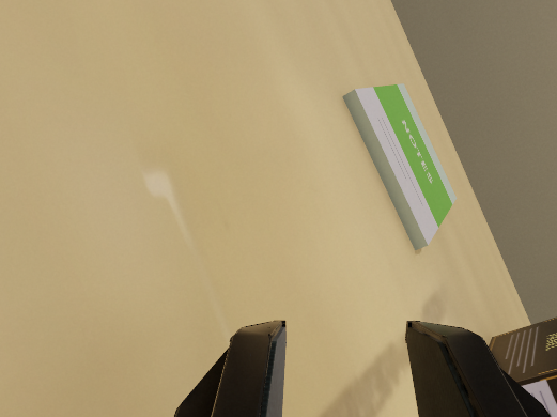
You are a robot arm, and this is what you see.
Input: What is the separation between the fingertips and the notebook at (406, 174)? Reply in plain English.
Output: Distance is 40.5cm.
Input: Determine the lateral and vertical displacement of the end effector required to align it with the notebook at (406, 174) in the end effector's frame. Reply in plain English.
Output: Move 8.2cm to the right and 5.5cm down.
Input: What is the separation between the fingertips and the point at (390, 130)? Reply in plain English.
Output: Distance is 42.3cm.
